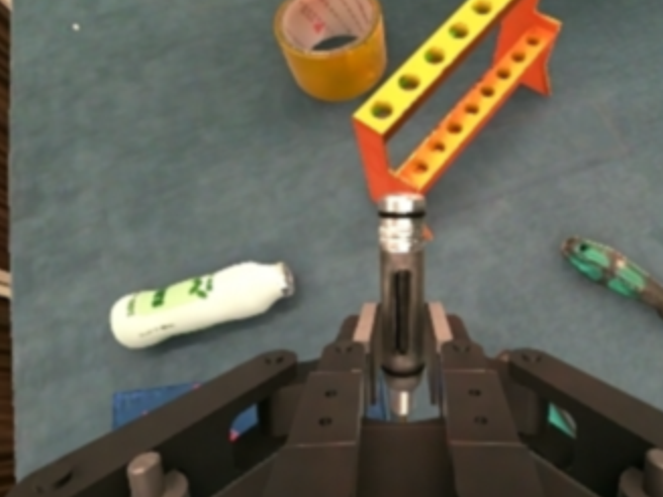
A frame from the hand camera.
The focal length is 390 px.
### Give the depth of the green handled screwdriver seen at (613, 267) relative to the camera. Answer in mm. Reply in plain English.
Depth: 229mm.

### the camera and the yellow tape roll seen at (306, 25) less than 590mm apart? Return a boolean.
true

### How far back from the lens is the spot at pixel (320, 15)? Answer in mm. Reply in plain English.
The spot at pixel (320, 15) sits about 368mm away.

